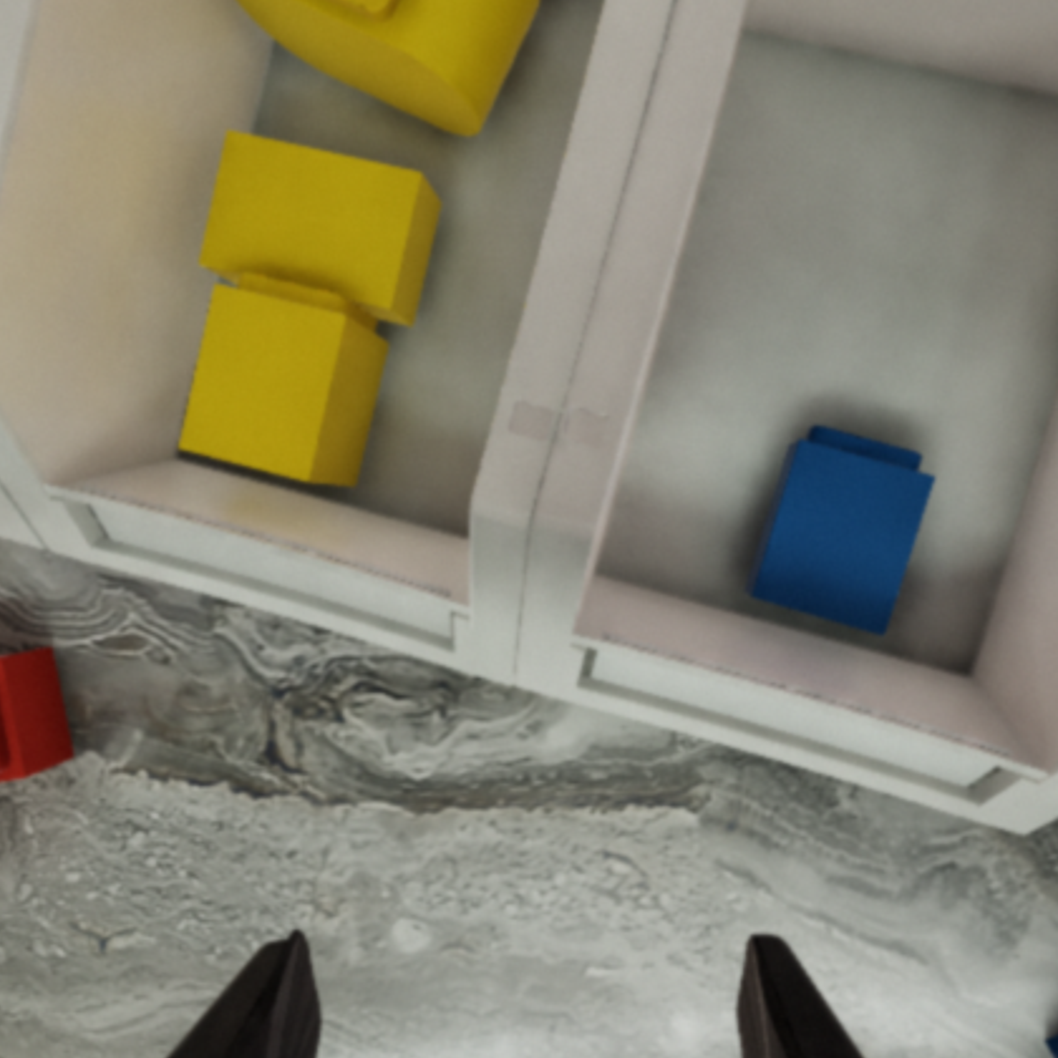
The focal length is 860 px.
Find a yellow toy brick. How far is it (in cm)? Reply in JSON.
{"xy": [316, 195], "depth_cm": 20.0}
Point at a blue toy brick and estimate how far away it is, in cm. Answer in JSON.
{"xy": [842, 487], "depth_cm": 19.9}
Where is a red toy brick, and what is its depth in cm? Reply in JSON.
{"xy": [8, 716], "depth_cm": 22.2}
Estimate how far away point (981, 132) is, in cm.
20.8
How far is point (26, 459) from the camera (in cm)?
17.8
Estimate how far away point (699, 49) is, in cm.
13.9
